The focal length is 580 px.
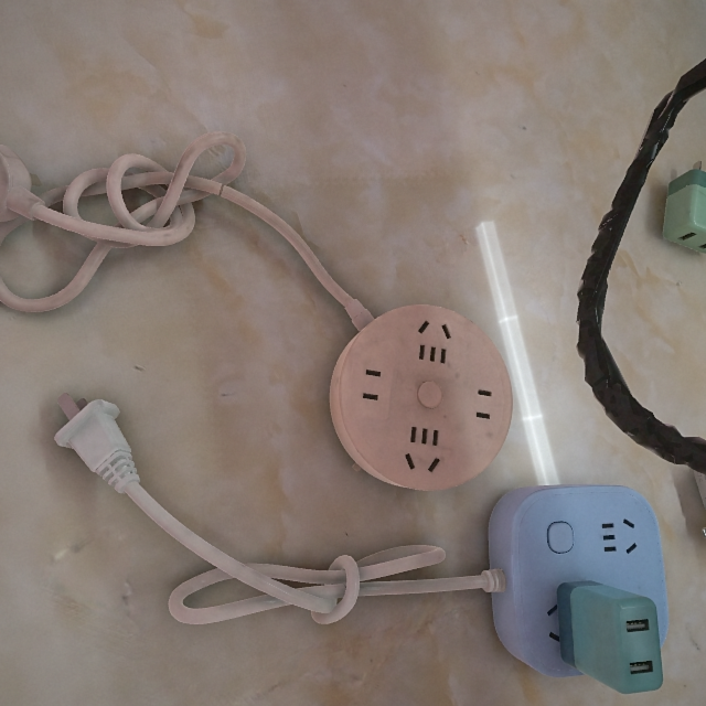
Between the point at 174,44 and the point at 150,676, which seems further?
the point at 174,44

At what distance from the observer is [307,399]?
1.068ft

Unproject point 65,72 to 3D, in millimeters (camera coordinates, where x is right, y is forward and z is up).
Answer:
(-160, 322, 156)

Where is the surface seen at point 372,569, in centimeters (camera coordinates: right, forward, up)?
(1.0, 29.1, -10.9)

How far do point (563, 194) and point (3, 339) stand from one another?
13.90 inches

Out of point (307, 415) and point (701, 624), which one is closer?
point (307, 415)

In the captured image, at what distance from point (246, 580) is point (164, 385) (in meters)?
0.11

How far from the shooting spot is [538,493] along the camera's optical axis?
32.0 cm

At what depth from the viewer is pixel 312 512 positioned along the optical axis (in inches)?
12.41

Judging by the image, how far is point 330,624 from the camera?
307 mm

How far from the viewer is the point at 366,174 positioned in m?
0.36

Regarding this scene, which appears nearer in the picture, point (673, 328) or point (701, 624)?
point (701, 624)

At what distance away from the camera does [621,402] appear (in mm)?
179

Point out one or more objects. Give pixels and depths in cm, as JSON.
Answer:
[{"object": "pink power strip cord", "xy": [345, 299], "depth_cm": 32.5}, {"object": "white power cord plug", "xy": [103, 446], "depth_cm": 26.9}, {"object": "pink round power strip", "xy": [412, 385], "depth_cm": 31.3}, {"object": "blue square power strip", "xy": [630, 547], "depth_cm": 33.3}, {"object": "teal plug", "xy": [611, 632], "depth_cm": 26.9}]

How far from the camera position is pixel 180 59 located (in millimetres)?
342

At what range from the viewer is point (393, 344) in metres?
0.31

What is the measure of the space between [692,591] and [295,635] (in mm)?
257

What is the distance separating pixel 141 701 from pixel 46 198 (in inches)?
9.91
